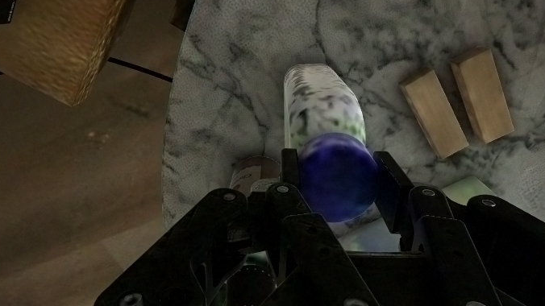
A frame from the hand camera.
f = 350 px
Range to the wooden block located at [444, 130]? In mm, please. Just the number. 283
Estimate the camera's range to the spot at [335, 102]. In mm, please. Just the number. 171
Estimate the camera's range to the spot at [526, 196]. In mm, please. Just the number. 326
By what amount is the spot at [496, 179] deeper than the spot at [468, 227]? In mm, please. Just the number. 202
closer to camera: the spot at [178, 246] or the spot at [430, 159]? spot at [178, 246]
Less than 170 mm from the camera: is that where the spot at [514, 117] is? No.
